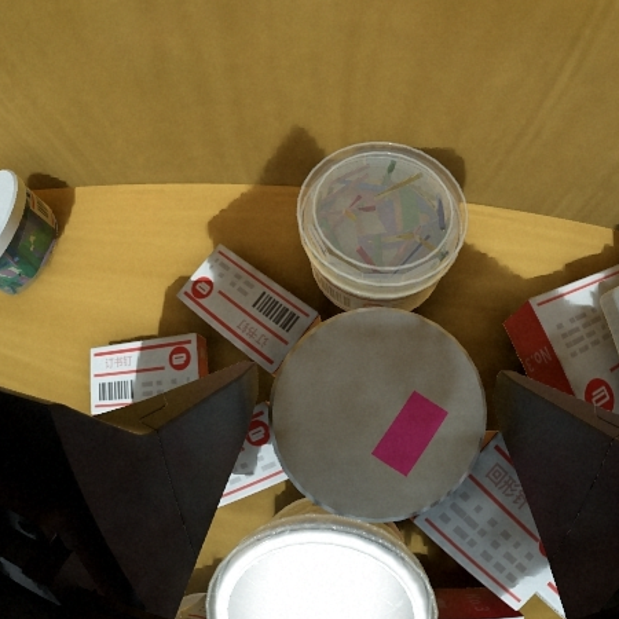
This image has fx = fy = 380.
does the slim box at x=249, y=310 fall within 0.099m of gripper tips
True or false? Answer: True.
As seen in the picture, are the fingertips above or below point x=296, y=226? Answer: Below.
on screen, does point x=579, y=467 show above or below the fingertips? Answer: Below.
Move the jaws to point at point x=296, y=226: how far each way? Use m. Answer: 0.033m to the left; 0.040m up.
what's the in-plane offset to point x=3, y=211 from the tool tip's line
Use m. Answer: 0.170m to the left; 0.059m up.
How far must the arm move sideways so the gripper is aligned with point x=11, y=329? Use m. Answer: 0.189m to the left.
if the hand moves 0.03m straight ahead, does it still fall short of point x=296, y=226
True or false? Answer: True.
